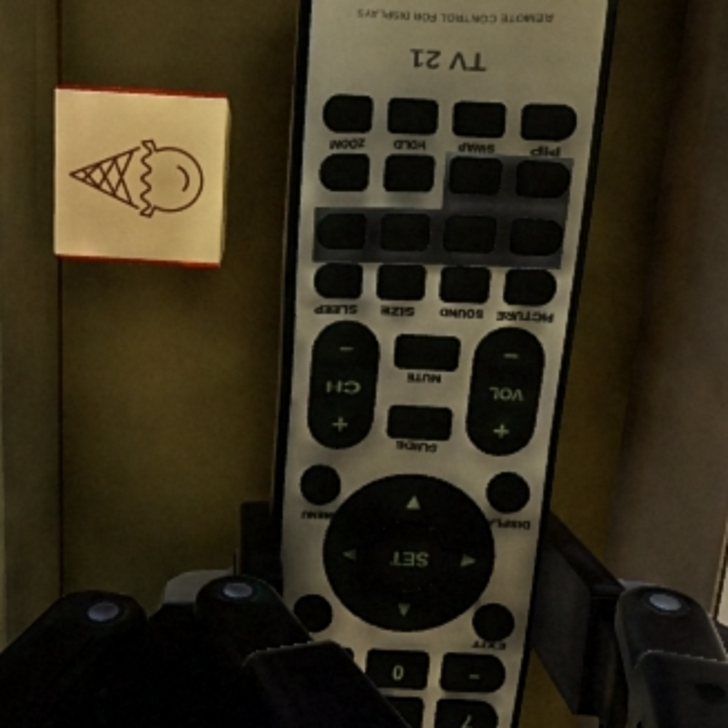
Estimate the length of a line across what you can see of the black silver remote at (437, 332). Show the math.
True size ~ 4.9 cm
Edges: (280, 312), (571, 349)
Size in the image = sqrt((571 - 280)**2 + (349 - 312)**2) = 293 px
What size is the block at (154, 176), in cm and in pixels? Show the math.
True size ~ 2.8 cm
Edges: (53, 171), (226, 181)
Size in the image = sqrt((226 - 53)**2 + (181 - 171)**2) = 173 px
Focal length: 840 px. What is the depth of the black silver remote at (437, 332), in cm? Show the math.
Depth = focal length * true size / size in the image = 840 * 4.9 / 293 = 14.0 cm
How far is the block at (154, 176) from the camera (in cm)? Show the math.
Depth = focal length * true size / size in the image = 840 * 2.8 / 173 = 13.6 cm
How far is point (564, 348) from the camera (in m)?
0.14
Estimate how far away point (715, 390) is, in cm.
14.1
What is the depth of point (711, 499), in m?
0.14
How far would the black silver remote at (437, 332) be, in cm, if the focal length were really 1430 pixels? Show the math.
Depth = focal length * true size / size in the image = 1430 * 4.9 / 293 = 23.9 cm
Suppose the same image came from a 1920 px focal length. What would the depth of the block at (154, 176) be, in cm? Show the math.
Depth = focal length * true size / size in the image = 1920 * 2.8 / 173 = 31.1 cm
